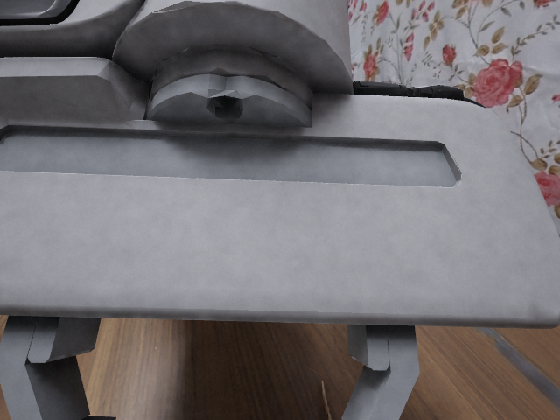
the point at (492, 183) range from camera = 8.8 centimetres
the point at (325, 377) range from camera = 24.2 centimetres
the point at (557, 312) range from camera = 7.7 centimetres
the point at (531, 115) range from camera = 47.4 centimetres
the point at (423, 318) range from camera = 7.6 centimetres
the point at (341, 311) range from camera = 7.6 centimetres
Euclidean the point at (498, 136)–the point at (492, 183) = 1.7 centimetres
